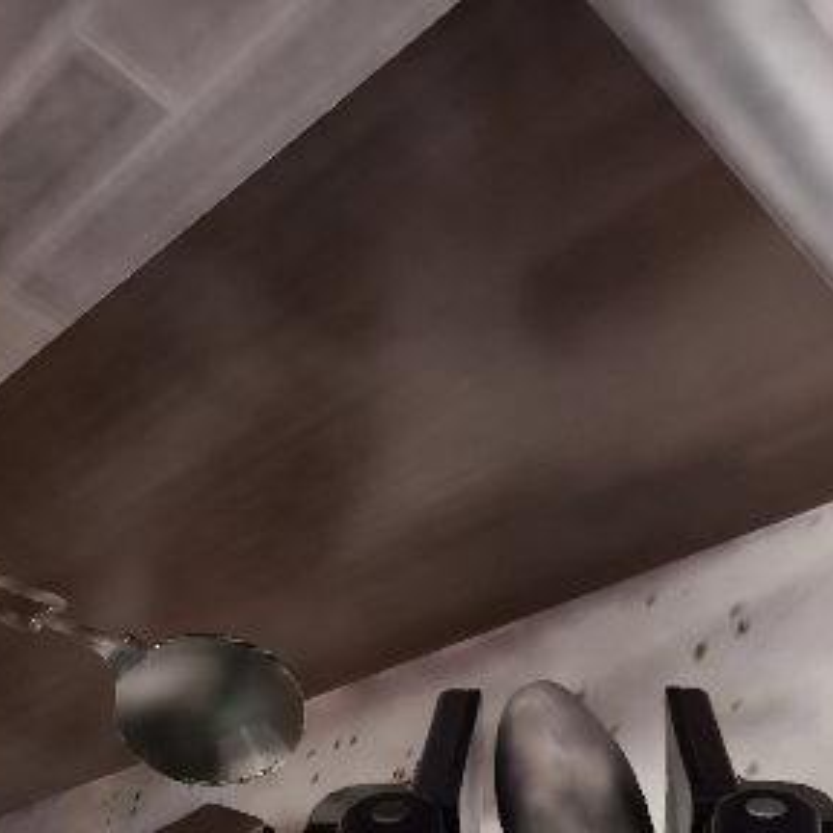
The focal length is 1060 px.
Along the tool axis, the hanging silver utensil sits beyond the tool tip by 5.4 cm.
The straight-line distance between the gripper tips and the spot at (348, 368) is 9.5 cm.
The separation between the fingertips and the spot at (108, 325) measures 12.8 cm.
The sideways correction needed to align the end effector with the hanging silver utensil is 7.9 cm to the left.
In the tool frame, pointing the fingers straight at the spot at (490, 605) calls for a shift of 2.1 cm to the left and 1.4 cm down.
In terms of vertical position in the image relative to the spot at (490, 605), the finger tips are further down.
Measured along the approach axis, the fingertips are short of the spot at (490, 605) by 12.3 cm.
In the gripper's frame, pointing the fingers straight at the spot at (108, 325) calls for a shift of 9.4 cm to the left and 6.4 cm up.
